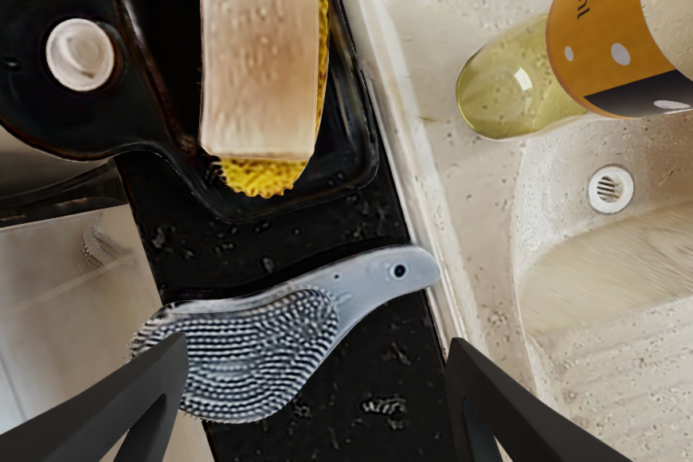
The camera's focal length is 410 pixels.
For the jaws to point directly at the beige soap bar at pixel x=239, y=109, the camera frame direction is up.
The lateral shift required before the jaws line up with the beige soap bar is 3 centimetres left.
Measured left/right from the fingertips, pixel x=609, y=252 sits 30 centimetres right.
The camera is separated from the beige soap bar by 16 centimetres.
Distance from the fingertips to the grey brush at pixel x=300, y=316: 11 centimetres.
The approach depth from the fingertips to pixel x=339, y=275 is about 10 centimetres.
Measured along the approach axis, the fingertips are short of pixel x=609, y=252 by 30 centimetres.
